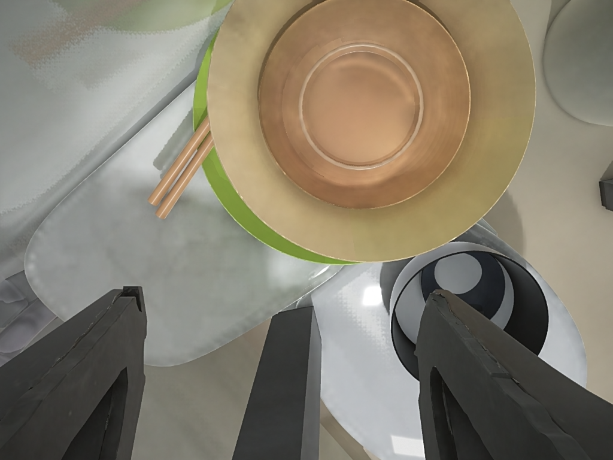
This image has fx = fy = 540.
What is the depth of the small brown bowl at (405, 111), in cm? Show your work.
Real span ≈ 12.6 cm
Edges: (258, 104), (470, 104)
Span in the image = 470 − 258 = 212 px
Depth = focal length × real span ÷ span in the image = 540 × 12.6 ÷ 212 = 32.1 cm
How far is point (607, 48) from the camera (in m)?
0.75
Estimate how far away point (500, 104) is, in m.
0.30
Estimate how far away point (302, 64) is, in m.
0.34
